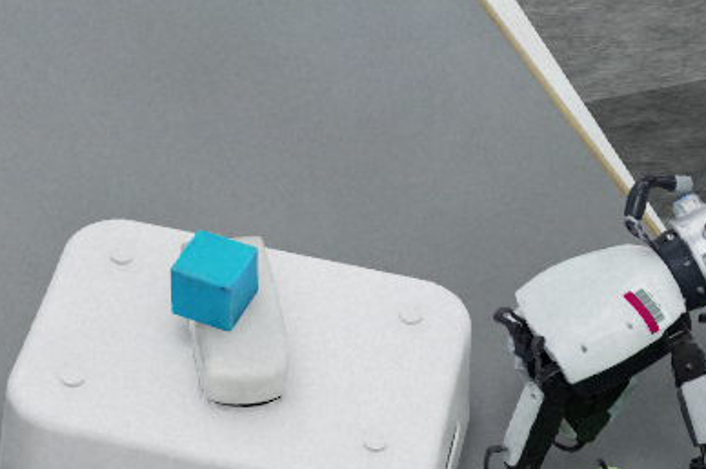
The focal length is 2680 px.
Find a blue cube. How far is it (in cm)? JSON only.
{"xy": [206, 282], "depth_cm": 156.2}
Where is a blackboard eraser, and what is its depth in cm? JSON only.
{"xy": [244, 377], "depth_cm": 156.5}
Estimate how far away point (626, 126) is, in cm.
314.6
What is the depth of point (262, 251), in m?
1.64
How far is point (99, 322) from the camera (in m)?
1.63
